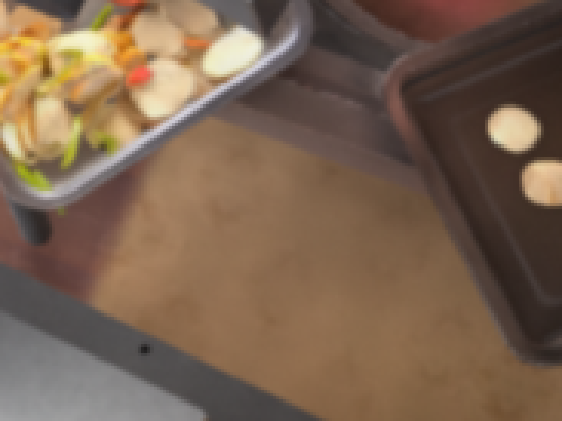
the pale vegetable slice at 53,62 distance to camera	1.34 m
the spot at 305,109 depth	1.36 m
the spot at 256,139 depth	2.26 m
